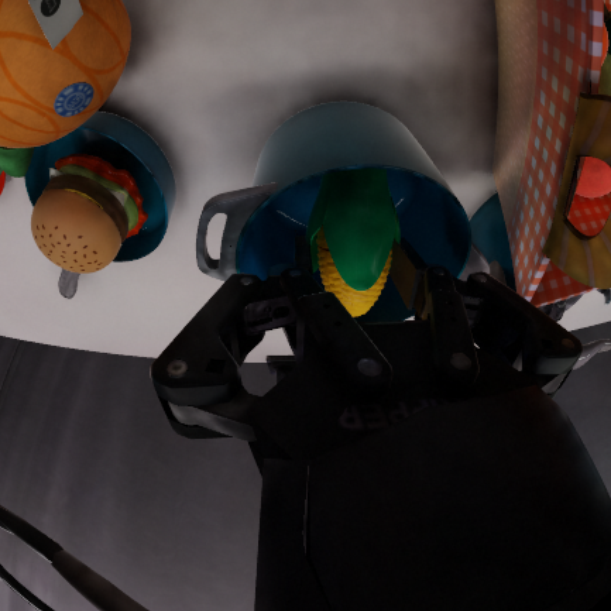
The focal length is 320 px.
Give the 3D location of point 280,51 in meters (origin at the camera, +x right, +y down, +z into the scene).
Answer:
(-0.011, -0.128, 0.128)

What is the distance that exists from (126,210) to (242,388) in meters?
0.154

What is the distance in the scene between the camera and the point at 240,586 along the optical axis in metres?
0.556

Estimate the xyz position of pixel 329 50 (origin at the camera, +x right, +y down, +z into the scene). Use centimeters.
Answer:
(1.5, -12.9, 12.8)

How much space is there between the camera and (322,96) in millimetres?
150

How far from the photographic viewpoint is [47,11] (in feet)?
0.151

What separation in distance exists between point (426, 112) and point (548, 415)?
178 millimetres

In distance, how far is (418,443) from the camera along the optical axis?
4.3cm

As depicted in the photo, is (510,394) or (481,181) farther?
(481,181)

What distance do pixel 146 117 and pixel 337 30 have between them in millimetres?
122

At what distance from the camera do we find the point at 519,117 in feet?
0.394

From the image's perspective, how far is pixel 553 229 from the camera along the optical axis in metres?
0.105

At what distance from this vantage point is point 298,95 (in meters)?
0.149

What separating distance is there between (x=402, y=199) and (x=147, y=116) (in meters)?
0.176

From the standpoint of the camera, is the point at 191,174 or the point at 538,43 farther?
the point at 191,174

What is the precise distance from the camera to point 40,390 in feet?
2.847

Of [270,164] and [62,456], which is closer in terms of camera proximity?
[270,164]
